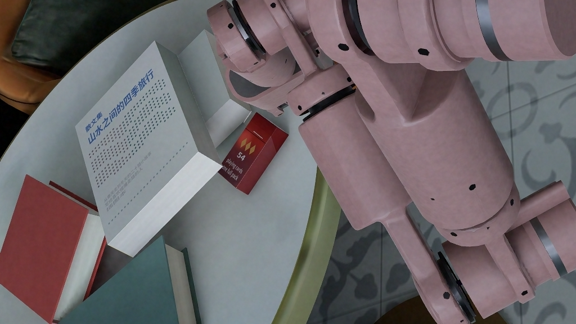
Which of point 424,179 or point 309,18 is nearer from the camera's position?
point 309,18

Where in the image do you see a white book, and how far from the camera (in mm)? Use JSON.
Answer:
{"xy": [144, 176], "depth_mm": 1497}

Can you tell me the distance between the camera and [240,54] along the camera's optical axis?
3.068 ft

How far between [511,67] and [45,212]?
40.12 inches

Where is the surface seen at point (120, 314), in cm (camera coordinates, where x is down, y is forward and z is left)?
(18.3, 147.6, 20.2)

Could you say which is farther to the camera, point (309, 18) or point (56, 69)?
point (56, 69)

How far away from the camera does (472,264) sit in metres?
0.908

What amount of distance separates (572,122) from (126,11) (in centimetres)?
82.1

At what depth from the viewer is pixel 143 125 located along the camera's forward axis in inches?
61.04

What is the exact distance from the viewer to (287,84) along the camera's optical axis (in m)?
1.095

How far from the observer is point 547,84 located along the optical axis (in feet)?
7.276

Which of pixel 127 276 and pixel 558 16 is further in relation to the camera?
pixel 127 276

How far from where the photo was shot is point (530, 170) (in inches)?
84.89

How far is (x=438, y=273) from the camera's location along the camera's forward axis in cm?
91.4

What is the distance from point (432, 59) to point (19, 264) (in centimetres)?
110.9

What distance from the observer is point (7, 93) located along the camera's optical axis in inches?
81.46

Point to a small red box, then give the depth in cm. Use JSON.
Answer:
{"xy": [256, 138], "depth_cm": 147.5}

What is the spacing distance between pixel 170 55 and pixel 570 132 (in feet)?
2.710

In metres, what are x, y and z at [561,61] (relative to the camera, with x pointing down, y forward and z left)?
(-0.183, 2.219, -0.495)
